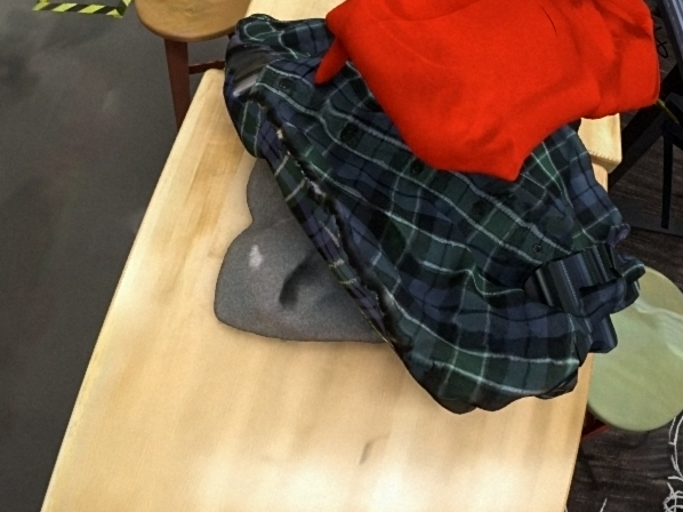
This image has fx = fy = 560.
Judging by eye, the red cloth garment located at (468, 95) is 29.1 cm from the camera.
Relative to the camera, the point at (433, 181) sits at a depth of 57.6 cm.
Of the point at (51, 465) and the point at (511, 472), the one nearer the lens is the point at (511, 472).
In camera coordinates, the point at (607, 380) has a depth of 95.0 cm.
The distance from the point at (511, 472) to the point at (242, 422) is 31.6 cm.
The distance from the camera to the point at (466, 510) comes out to 58.7 cm.
